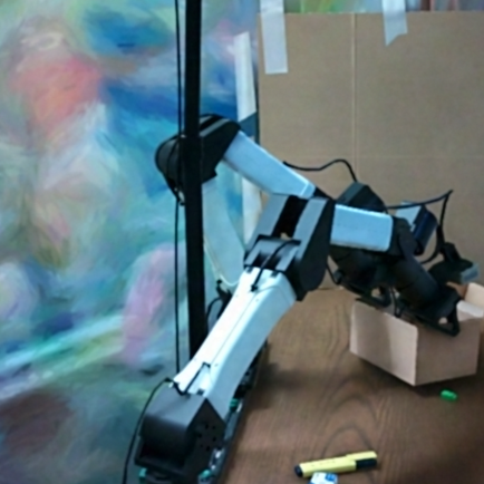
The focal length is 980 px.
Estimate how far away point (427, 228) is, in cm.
154.4
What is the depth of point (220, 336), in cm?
119.0
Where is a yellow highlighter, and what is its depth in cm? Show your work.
Position in the image: (303, 468)
Endpoints: (295, 471), (355, 462)
Size in the image = sqrt((355 - 295)^2 + (471 - 462)^2) = 61 px
True size: about 8.5 cm
Depth = focal length * true size / size in the image = 980 * 8.5 / 61 = 136.6 cm
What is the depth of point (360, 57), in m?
2.050
